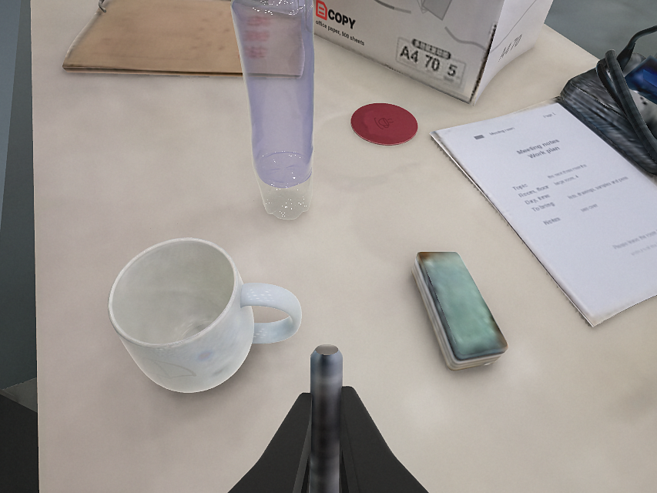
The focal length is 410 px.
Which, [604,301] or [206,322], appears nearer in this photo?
[206,322]

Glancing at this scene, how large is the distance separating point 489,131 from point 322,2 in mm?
336

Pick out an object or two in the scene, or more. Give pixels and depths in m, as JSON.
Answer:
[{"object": "red round coaster", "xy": [376, 120], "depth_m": 0.545}, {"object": "black cable", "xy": [614, 74], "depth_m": 0.544}, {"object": "green rectangular block", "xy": [481, 338], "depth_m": 0.323}, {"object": "white mug", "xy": [169, 291], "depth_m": 0.331}, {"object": "lavender water bottle", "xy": [279, 131], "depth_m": 0.338}]

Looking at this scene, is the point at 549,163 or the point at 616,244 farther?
the point at 549,163

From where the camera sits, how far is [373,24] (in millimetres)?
595

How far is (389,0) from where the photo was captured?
553mm

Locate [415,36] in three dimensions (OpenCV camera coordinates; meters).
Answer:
(0.121, -0.292, 0.562)

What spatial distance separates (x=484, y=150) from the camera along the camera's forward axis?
51.3 cm

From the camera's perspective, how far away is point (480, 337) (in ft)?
1.061

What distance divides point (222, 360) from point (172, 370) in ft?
0.107

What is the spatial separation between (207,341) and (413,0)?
0.505 m

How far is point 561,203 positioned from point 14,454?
0.709 metres

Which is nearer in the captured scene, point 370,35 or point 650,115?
point 650,115

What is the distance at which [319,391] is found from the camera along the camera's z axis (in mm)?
103

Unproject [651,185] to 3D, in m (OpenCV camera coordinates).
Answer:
(0.394, -0.074, 0.482)

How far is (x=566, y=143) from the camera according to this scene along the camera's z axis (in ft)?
1.726

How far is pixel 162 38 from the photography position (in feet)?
2.141

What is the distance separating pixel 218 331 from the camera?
25.7 cm
